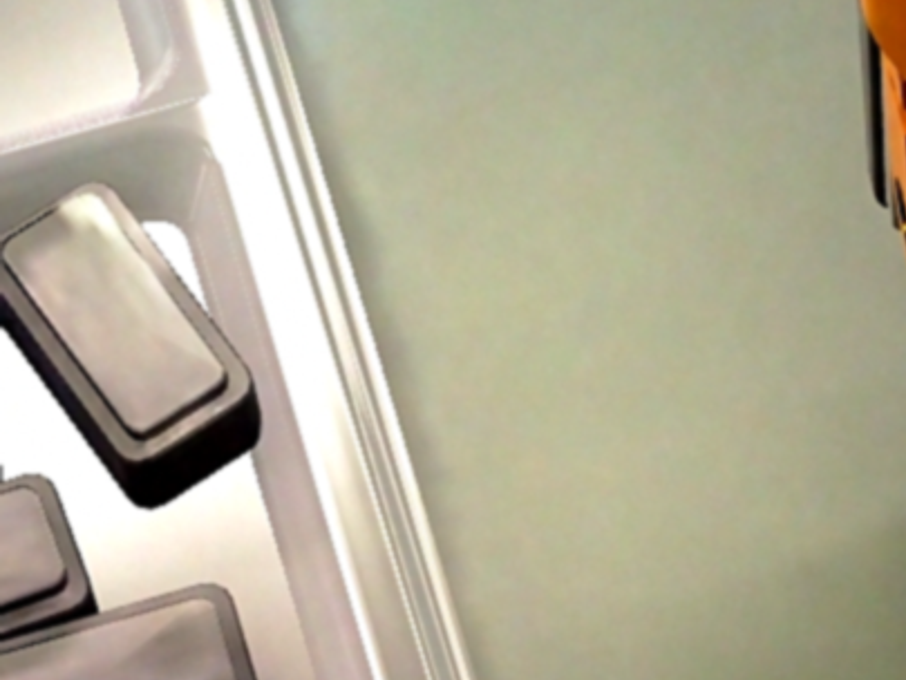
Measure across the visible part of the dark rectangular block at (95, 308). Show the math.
Physical span ≈ 2.9 cm
Edges: (29, 217), (215, 471)
Span in the image = √((215 - 29)² + (471 - 217)²) = 315 px
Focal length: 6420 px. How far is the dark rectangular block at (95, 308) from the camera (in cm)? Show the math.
Distance from the camera = focal length × physical span / span in the image = 6420 × 2.9 / 315 = 59.1 cm
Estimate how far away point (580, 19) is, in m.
0.62
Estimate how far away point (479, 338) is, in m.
0.60
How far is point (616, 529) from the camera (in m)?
0.59
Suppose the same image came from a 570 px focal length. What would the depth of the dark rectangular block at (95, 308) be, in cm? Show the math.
Distance from the camera = focal length × physical span / span in the image = 570 × 2.9 / 315 = 5.2 cm
